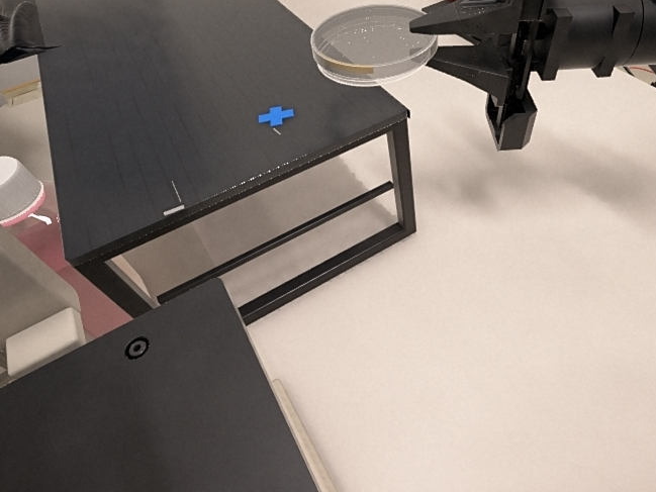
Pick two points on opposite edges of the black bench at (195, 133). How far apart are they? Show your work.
Real span ≈ 26.2 cm
Edges: (50, 153), (405, 106)
Span in the image = √((405 − 50)² + (153 − 106)²) = 358 px
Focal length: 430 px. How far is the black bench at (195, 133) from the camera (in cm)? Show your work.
Distance from the camera = focal length × real span / span in the image = 430 × 26.2 / 358 = 31.5 cm
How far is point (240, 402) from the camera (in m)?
0.17
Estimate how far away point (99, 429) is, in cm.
17.0
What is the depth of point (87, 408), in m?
0.18
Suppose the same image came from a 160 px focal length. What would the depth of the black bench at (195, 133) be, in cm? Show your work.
Distance from the camera = focal length × real span / span in the image = 160 × 26.2 / 358 = 11.7 cm
